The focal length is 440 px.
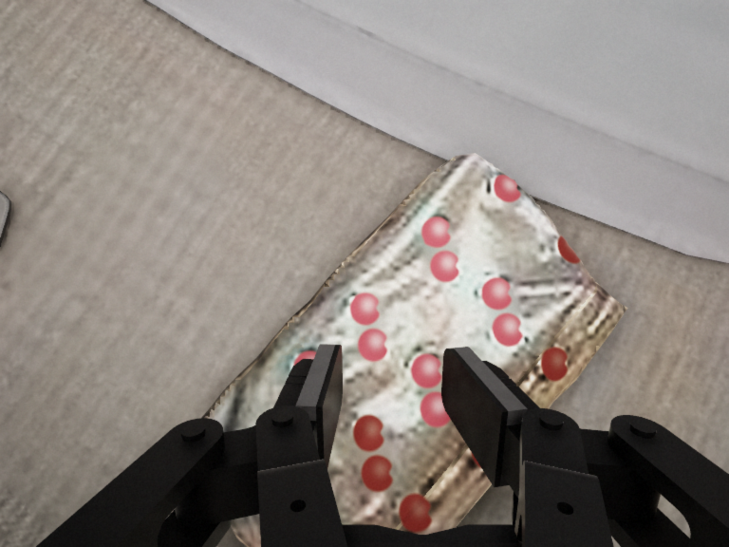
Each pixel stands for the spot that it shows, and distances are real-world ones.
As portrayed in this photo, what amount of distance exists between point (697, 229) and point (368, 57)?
15.1 cm

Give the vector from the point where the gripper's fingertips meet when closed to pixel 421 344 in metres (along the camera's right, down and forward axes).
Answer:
(0.010, -0.009, 0.012)

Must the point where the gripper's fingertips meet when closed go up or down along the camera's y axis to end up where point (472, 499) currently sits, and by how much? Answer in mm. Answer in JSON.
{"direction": "down", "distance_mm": 40}

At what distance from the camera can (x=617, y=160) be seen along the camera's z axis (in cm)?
18.0

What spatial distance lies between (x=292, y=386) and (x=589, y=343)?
0.105 meters

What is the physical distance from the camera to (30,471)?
0.505 feet

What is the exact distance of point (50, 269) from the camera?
16.6 centimetres

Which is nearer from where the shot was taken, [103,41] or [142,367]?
[142,367]

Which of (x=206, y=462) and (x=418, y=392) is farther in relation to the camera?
(x=418, y=392)

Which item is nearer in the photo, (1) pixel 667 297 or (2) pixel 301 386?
(2) pixel 301 386

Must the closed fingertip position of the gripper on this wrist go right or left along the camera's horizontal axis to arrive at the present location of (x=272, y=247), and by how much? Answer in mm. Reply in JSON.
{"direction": "left", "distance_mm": 45}

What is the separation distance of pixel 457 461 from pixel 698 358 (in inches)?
4.19

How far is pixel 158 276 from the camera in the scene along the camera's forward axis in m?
0.167

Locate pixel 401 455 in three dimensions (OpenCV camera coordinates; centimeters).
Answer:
(1.2, 5.9, 14.3)

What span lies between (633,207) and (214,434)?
17.4 cm

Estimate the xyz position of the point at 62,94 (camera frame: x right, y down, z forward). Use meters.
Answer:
(-0.123, -0.073, 0.178)

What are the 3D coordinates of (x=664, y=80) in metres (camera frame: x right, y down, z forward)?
(0.128, -0.082, 0.187)

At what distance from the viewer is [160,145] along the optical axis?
17.6 centimetres

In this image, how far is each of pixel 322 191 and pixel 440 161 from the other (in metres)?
0.050

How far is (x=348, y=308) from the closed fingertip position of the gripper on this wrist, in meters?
0.029

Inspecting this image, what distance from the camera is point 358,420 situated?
14.7 centimetres

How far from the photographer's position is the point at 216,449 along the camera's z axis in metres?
0.093

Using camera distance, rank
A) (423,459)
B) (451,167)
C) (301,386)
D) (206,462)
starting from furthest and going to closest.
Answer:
(451,167), (423,459), (301,386), (206,462)

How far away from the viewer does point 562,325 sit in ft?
0.503

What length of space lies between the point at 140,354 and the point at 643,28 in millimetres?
247

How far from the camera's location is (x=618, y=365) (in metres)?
0.168

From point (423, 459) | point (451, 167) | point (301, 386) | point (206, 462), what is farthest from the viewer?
point (451, 167)
